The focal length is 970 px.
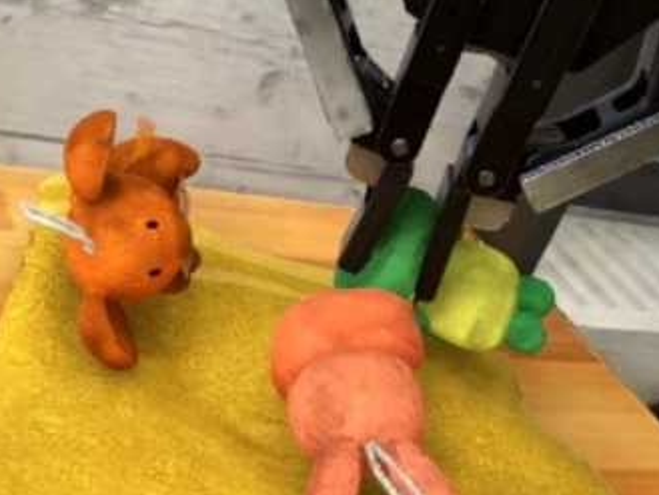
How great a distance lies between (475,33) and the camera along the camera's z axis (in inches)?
10.16

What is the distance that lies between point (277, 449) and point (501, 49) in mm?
123

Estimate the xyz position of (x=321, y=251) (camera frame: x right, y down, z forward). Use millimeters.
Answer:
(-4, 2, 408)

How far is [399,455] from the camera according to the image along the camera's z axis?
224 millimetres

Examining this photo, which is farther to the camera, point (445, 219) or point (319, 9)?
point (445, 219)

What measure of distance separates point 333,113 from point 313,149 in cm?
16.8

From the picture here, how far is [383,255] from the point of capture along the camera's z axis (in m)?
0.290

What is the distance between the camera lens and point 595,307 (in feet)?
1.476

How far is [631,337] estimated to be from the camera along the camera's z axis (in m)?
0.444

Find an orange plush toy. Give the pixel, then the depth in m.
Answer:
(109,195), 0.255 m

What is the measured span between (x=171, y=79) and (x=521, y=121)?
0.568 feet

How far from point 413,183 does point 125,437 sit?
0.250 meters

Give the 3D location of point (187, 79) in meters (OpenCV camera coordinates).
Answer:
(-0.058, -0.067, 0.392)

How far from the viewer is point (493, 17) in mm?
256

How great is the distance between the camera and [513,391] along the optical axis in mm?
337

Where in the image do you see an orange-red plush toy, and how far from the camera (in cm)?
(339,349), 24.4 cm

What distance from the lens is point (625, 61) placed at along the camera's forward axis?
405 mm
